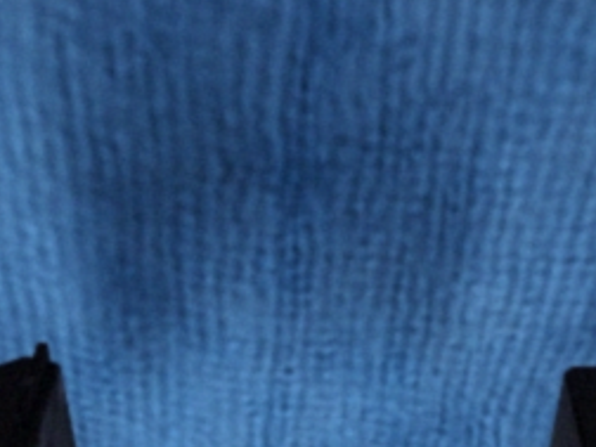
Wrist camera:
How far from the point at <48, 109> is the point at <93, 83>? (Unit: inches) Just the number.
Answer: 0.2
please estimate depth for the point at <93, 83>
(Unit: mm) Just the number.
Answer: 87
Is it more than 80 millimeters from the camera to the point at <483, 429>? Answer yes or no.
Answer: Yes
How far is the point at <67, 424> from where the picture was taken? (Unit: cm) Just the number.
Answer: 9.0
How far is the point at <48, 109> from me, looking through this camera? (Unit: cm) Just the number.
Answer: 8.9
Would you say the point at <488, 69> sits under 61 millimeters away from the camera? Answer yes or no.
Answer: No
